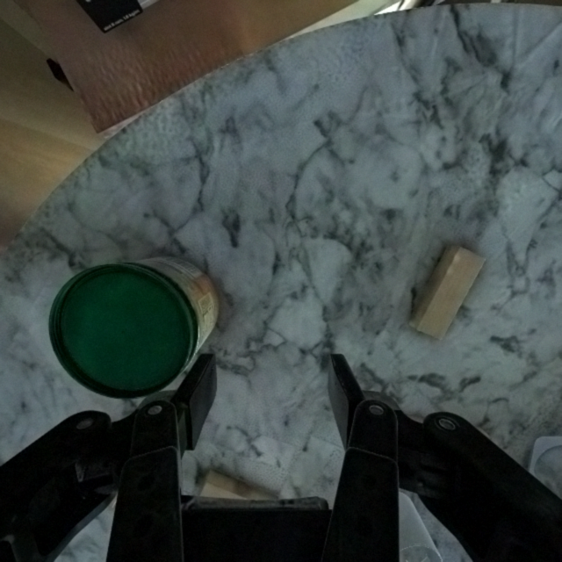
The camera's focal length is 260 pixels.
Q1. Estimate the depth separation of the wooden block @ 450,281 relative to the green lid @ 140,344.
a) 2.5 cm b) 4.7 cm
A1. b

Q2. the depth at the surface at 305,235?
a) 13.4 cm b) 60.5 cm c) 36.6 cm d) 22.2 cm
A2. d

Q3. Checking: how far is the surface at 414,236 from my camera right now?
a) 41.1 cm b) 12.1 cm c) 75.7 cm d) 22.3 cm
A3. d

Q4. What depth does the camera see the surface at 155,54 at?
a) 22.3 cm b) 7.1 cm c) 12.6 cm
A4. a

